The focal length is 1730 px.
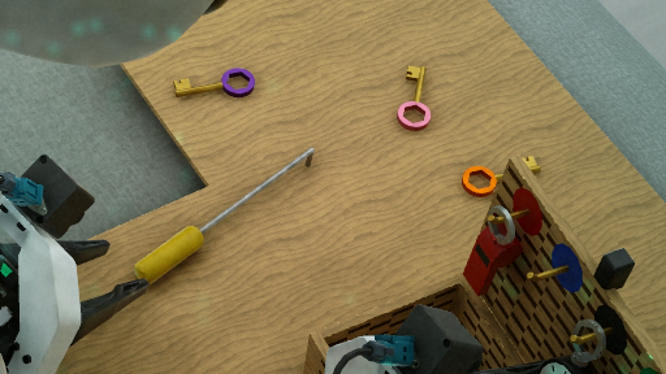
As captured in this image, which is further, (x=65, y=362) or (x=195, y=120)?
(x=195, y=120)

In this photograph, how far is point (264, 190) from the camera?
1.083 m

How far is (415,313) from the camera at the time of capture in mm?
788

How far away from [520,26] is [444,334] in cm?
49.2

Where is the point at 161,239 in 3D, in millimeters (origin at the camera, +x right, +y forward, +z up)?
(-104, 1053, -32)

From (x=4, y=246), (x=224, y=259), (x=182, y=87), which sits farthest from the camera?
(x=182, y=87)

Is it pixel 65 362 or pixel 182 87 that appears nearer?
pixel 65 362

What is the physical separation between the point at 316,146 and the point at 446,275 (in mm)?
124

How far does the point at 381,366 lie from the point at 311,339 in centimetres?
15.4

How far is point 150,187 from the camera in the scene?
1103 mm

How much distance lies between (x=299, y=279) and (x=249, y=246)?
3.9cm

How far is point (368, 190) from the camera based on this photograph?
42.93 inches

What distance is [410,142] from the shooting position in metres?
1.117

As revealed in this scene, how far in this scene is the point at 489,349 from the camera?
97.5 centimetres

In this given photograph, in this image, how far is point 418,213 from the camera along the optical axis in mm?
1083

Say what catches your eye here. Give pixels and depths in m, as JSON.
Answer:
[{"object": "orange-headed key", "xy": [472, 190], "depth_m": 1.093}, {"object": "purple-headed key", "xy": [180, 87], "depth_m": 1.120}, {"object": "pink-headed key", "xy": [402, 121], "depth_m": 1.121}]

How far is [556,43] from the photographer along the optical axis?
1222mm

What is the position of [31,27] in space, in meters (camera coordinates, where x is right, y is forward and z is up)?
(-0.077, 0.442, 0.041)
